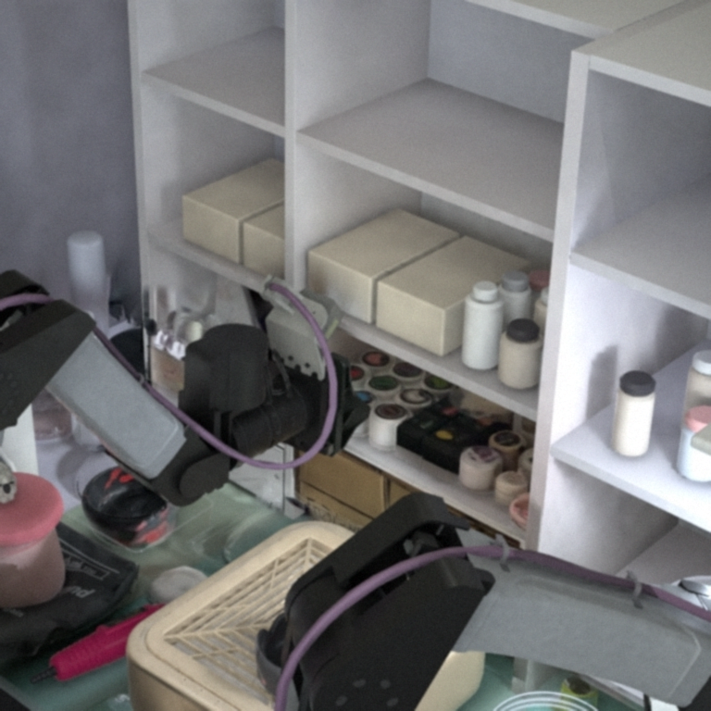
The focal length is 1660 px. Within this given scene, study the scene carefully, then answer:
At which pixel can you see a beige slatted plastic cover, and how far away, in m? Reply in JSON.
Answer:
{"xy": [148, 679], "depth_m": 1.430}

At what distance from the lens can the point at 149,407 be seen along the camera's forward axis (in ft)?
4.510

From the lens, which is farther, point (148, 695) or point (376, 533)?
point (148, 695)

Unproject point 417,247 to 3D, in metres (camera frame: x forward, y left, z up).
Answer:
(1.605, -0.060, 0.104)

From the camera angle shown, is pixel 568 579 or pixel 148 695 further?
pixel 148 695

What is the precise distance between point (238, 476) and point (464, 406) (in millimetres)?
283

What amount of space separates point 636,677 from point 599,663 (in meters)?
0.028

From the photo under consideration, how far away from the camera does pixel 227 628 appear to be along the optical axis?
1472 mm

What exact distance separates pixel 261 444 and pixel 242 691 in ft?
0.730

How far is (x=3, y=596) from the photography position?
1585 millimetres

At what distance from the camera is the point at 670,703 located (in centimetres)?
102.2

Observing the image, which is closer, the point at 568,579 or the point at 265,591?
the point at 568,579

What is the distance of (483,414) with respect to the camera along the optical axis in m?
1.640

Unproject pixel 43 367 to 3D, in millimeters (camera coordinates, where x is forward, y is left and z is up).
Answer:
(1247, 234, -9)

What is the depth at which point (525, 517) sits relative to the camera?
5.053 feet

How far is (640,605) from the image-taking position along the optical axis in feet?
3.277

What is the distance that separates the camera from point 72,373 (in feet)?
4.240

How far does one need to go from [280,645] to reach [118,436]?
23.8 cm

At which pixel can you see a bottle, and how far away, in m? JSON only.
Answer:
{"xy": [518, 331], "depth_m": 1.457}
